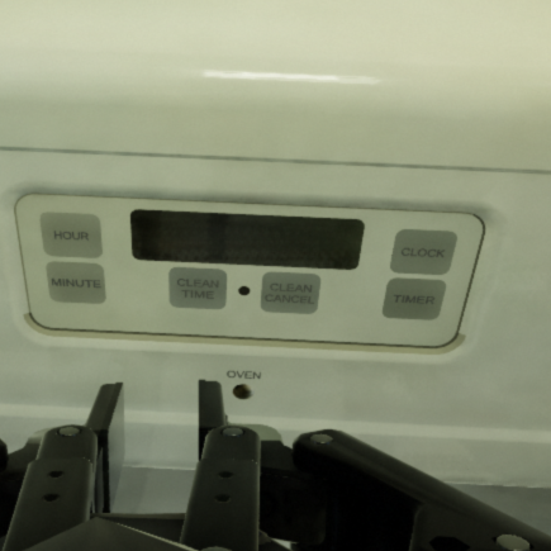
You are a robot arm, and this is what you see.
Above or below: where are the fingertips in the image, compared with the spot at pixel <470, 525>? above
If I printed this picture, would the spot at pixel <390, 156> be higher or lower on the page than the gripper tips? higher
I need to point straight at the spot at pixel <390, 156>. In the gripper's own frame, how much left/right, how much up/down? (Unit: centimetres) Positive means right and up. (6, 7)
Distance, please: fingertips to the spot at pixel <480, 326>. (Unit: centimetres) 11
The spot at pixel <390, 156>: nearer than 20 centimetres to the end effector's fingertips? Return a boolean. true
